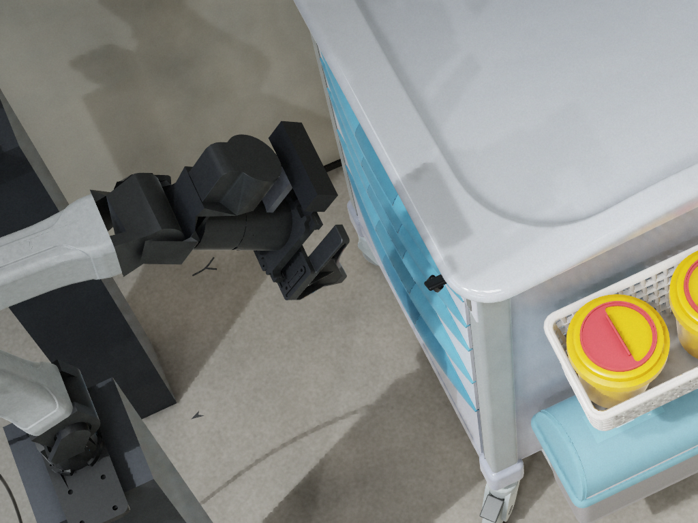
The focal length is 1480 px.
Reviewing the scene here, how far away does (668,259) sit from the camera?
1.873 metres

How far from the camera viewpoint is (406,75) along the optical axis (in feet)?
6.192

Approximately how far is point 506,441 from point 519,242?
0.589 metres

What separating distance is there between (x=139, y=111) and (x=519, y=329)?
2.947ft

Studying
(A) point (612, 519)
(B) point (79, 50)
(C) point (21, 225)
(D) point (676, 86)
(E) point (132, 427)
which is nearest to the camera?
(E) point (132, 427)

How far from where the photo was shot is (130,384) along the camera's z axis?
102.26 inches

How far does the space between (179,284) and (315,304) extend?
0.270 metres

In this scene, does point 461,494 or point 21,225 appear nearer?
point 21,225

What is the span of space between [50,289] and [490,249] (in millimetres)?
594

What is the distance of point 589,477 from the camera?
2.072 metres

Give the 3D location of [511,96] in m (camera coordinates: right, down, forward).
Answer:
(0.204, -0.207, 1.857)

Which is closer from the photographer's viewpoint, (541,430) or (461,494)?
(541,430)

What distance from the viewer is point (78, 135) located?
2.508 meters

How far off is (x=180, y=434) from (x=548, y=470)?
0.669m

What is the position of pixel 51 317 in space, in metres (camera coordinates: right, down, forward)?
(-0.462, 0.086, 2.297)

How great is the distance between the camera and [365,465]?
264.4 cm

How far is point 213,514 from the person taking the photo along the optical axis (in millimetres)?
2637

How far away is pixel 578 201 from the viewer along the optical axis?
1780 mm

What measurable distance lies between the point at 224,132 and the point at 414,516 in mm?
765

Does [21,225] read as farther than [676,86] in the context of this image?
Yes

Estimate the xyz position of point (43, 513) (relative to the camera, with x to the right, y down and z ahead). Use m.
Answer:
(-0.347, 0.287, 1.684)

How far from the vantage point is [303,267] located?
1.460 meters

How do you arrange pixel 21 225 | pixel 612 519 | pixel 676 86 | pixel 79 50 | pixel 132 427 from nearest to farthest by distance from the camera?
1. pixel 132 427
2. pixel 676 86
3. pixel 21 225
4. pixel 79 50
5. pixel 612 519
